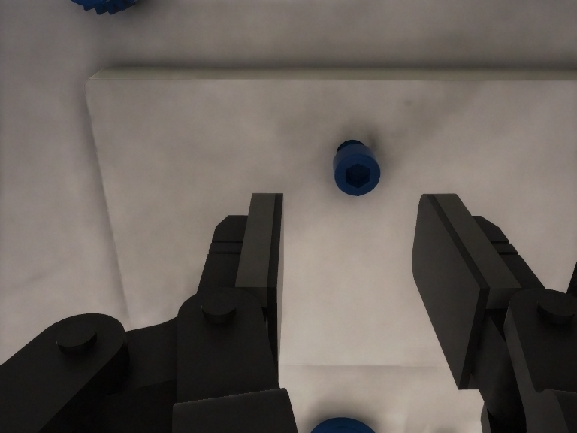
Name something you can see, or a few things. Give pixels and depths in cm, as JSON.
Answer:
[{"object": "small blue fastener", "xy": [348, 166], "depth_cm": 13.7}]

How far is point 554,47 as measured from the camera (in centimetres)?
14.8

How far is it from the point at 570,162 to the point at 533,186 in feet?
0.039

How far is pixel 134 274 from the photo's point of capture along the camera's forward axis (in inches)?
6.79

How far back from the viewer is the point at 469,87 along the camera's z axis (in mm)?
141

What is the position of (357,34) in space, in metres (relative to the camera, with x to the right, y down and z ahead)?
(0.020, -0.052, 0.147)

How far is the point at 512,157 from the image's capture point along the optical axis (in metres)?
0.151

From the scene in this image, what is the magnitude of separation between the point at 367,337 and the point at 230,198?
7.2cm

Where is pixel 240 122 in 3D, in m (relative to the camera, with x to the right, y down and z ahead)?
(-0.013, -0.027, 0.146)

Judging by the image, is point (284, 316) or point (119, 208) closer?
point (119, 208)

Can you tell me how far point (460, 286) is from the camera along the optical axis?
0.090 metres

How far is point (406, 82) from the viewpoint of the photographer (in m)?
0.140

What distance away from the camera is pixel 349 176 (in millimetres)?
143

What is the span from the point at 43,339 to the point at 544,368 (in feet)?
0.213

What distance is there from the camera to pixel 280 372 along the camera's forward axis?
0.213m

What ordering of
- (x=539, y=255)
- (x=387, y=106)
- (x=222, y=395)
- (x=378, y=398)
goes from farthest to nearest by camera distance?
(x=378, y=398) → (x=539, y=255) → (x=387, y=106) → (x=222, y=395)

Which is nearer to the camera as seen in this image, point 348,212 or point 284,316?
point 348,212

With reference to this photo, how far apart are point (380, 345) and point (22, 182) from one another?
13.5 centimetres
